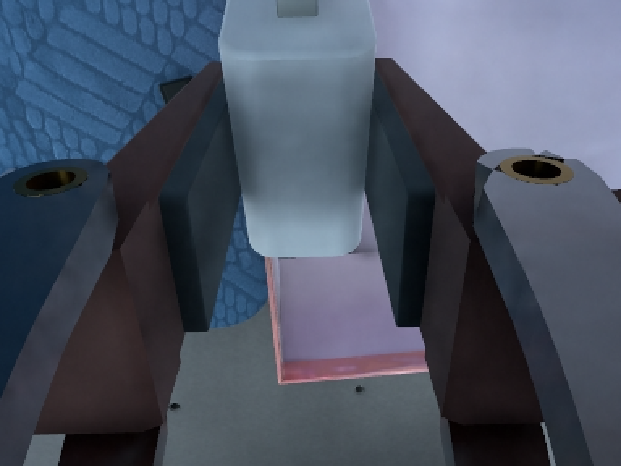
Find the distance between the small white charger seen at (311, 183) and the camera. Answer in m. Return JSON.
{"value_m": 0.091}
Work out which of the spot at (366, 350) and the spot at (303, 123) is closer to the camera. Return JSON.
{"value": "spot at (303, 123)"}
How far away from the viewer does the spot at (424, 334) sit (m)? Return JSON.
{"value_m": 0.062}
